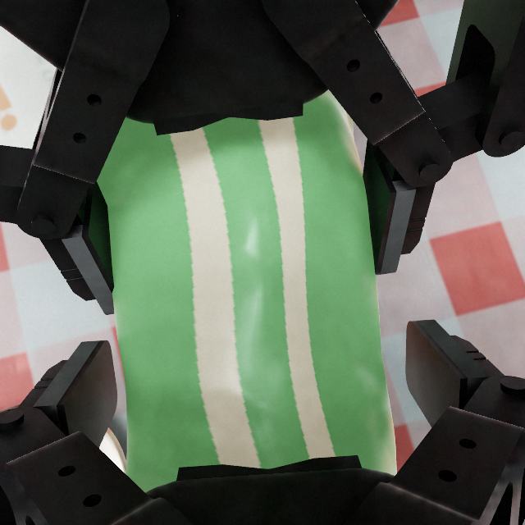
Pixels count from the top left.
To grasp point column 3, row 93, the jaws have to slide left.
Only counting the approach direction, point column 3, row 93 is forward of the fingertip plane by 10cm.
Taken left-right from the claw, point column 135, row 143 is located 3cm left.
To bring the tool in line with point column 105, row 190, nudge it left.
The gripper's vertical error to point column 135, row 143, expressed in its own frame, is 6cm up.
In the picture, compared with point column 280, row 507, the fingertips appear higher.
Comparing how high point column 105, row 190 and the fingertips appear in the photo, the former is higher.
